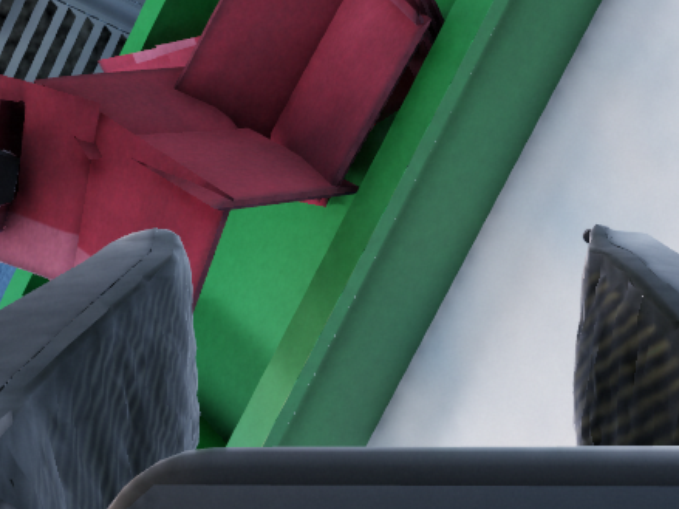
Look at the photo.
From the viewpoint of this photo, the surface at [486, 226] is 21.7 inches away.
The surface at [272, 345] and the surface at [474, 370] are 5.6 inches apart.
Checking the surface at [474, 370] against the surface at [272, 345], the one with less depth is the surface at [474, 370].
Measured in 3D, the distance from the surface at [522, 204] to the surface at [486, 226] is 0.9 inches.
